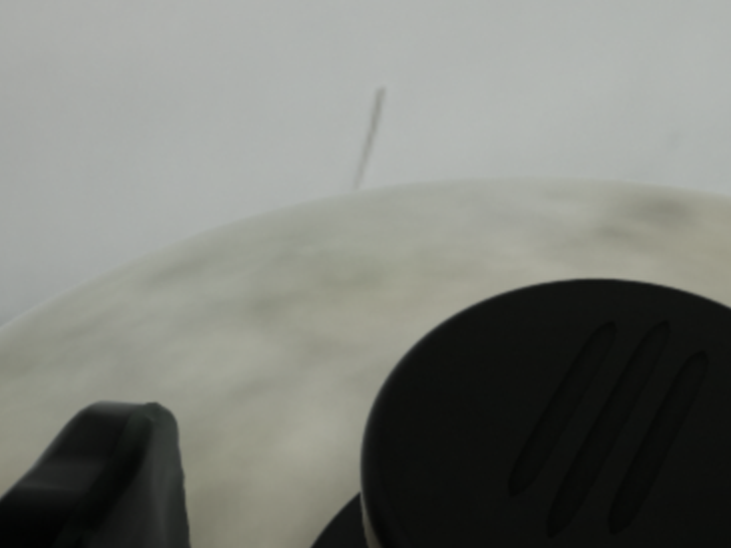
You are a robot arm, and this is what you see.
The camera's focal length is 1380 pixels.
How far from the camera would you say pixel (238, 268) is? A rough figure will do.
17 centimetres.
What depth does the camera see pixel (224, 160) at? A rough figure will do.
30 centimetres.
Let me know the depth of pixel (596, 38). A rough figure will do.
32 centimetres.
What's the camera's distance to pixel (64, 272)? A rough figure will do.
30 centimetres.
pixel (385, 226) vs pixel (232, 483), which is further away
Pixel (385, 226).
